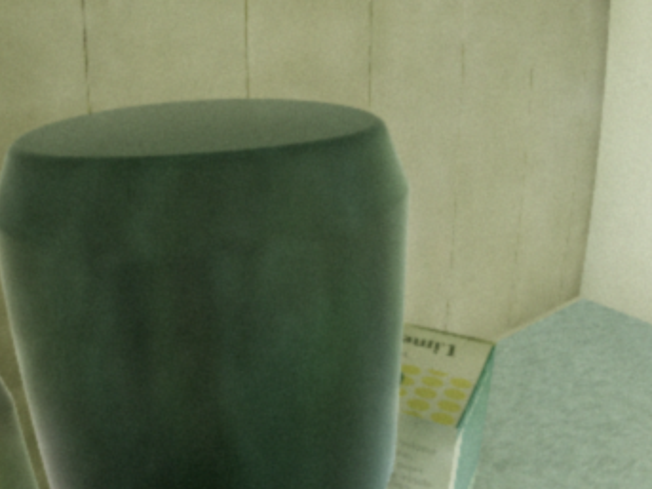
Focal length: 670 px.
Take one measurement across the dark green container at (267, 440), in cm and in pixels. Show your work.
Physical span: about 7.3 cm
Opposite edges: (23, 380), (400, 358)
Apparent span = sqrt((400 - 23)^2 + (380 - 358)^2) = 378 px
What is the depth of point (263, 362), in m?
0.107
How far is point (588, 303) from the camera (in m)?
0.581
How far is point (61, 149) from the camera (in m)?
0.104
